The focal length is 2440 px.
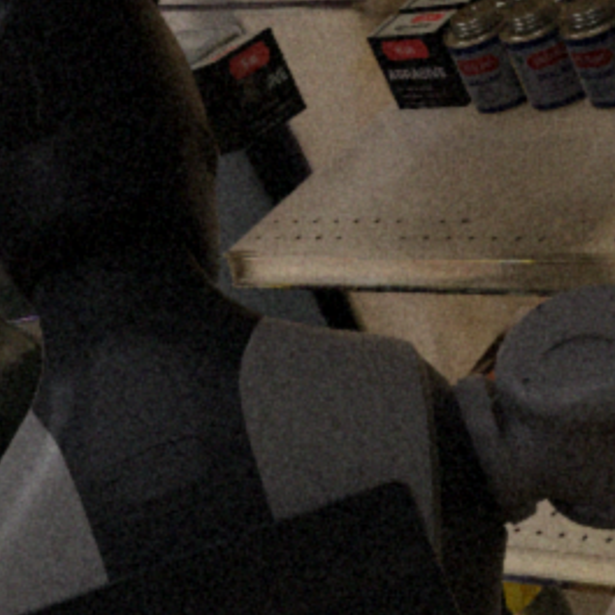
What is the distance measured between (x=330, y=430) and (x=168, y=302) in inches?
4.77

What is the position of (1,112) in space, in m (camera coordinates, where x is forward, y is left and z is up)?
(1.408, 0.177, 0.113)

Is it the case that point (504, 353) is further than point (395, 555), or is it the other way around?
point (504, 353)

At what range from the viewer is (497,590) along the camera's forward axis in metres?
1.509

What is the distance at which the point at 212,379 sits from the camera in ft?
4.658

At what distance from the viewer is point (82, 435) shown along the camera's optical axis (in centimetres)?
142.9

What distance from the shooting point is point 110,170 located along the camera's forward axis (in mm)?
1408

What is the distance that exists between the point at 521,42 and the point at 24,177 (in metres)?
0.809

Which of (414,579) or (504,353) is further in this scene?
(504,353)

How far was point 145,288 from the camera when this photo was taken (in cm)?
143.0

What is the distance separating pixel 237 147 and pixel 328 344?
676mm

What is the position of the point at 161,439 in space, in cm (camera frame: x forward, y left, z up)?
(141.4, 8.4, -7.6)

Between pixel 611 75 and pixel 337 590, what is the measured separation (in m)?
0.845

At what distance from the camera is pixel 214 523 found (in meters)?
1.404

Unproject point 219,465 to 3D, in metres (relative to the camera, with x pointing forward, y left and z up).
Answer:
(1.406, 0.051, -0.090)

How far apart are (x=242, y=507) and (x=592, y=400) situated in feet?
0.711

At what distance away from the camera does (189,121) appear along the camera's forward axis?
146.2 cm

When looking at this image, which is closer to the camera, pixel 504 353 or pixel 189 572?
pixel 189 572

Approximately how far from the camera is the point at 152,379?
1.423 meters

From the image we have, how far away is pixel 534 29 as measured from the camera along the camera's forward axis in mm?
2125

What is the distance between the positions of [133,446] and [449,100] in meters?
0.916
